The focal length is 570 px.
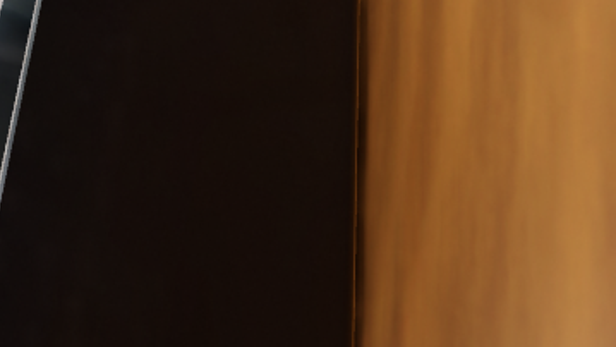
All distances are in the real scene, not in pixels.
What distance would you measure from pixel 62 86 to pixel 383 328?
0.047 meters

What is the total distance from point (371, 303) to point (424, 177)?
1.7 centimetres

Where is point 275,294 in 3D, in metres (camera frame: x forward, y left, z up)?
(0.064, 0.004, -0.013)

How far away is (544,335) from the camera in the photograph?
56 mm

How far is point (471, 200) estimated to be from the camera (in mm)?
64

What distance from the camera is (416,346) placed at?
0.222 feet

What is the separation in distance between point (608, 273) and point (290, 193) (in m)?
0.031

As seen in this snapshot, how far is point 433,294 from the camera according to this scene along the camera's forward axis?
0.219 feet

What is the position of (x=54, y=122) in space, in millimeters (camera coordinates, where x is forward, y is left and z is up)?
(48, 22, 4)

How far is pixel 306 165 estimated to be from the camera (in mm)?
70

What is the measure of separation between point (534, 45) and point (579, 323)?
0.087ft

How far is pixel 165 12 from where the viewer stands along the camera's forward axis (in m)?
0.058

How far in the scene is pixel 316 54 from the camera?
74 mm

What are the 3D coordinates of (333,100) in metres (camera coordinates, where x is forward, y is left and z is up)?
(0.075, -0.003, 0.010)

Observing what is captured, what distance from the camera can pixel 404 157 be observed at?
0.074 meters

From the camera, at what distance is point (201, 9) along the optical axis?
61mm

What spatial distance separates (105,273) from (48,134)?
1.3 cm
